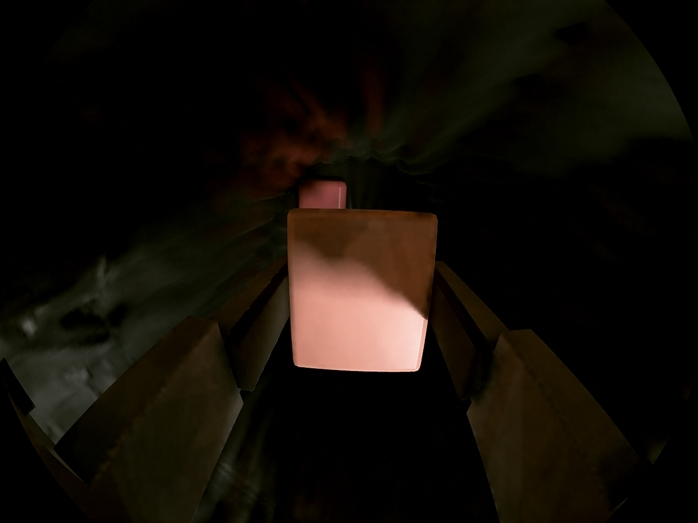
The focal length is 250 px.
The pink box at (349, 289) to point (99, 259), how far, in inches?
It's about 4 in.
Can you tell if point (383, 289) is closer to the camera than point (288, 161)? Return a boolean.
true
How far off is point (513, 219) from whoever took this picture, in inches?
About 5 in.
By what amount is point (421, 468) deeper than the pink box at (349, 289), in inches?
Approximately 2 in.
